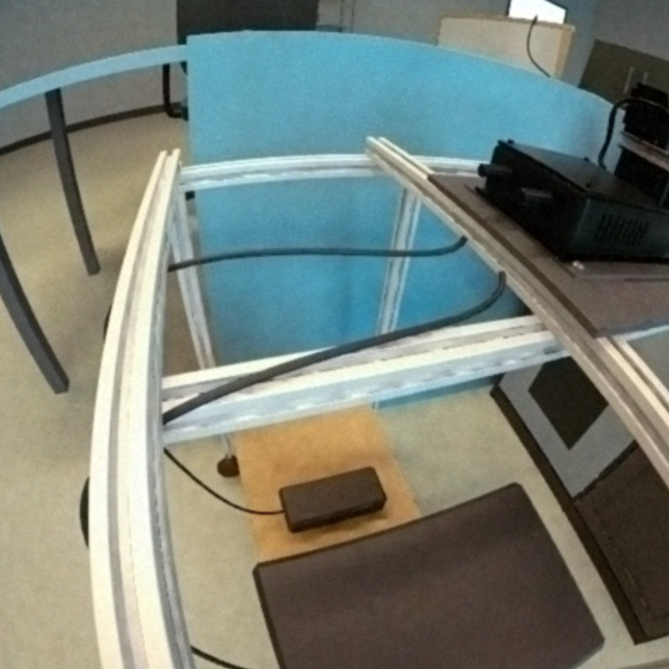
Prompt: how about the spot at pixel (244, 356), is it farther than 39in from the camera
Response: Nope

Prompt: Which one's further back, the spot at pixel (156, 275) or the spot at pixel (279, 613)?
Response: The spot at pixel (279, 613)

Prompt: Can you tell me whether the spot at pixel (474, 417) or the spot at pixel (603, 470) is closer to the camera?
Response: The spot at pixel (603, 470)

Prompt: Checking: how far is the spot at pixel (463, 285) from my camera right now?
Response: Roughly 29.3in

